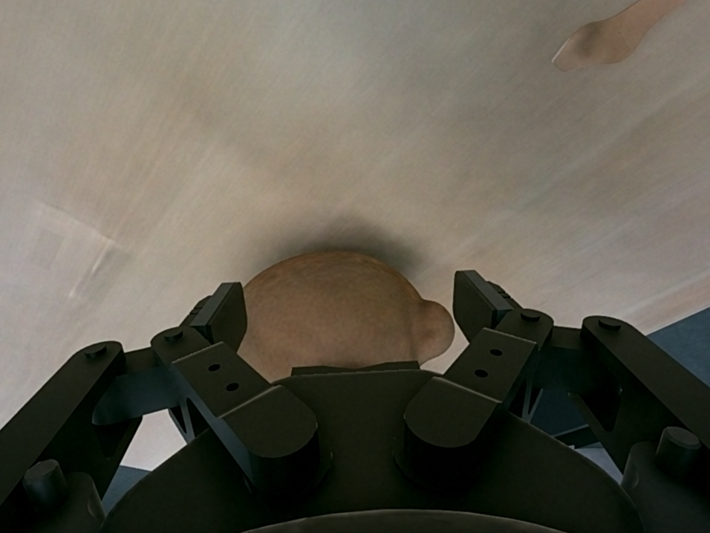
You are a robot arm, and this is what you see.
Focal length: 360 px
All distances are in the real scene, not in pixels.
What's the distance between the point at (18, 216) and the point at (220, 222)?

Somewhere around 13.4 cm.

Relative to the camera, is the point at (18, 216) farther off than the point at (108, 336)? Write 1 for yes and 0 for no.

0

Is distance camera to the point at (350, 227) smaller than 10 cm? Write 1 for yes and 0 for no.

0

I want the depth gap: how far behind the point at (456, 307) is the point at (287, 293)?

Depth difference is 6.4 cm.

